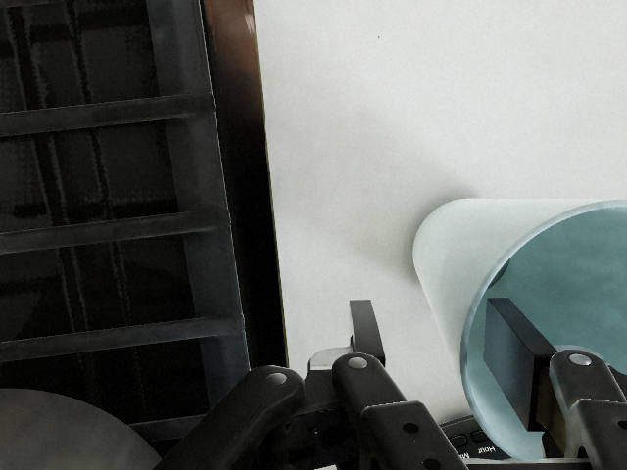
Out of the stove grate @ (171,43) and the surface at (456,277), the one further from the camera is the stove grate @ (171,43).
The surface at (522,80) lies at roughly 10.5 inches from the camera.
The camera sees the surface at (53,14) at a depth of 10.1 inches.
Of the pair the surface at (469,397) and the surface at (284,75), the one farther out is the surface at (284,75).
